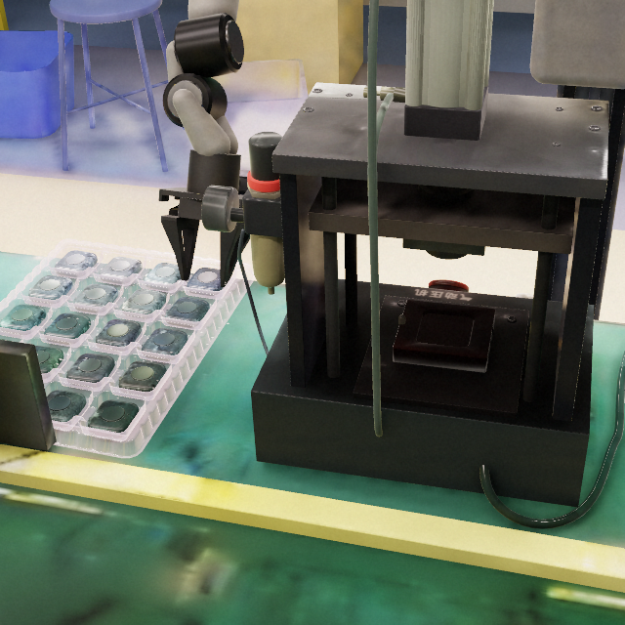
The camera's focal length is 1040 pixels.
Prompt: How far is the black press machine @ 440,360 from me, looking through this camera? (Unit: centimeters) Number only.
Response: 87.7

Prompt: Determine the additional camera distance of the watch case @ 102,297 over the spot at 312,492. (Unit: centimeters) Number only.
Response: 24.3

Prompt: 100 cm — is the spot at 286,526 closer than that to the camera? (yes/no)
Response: yes

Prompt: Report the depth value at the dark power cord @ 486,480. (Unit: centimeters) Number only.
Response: 85.3

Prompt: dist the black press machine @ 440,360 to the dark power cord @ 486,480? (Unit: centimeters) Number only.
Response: 10.6

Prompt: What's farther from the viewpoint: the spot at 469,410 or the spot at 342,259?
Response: spot at 342,259

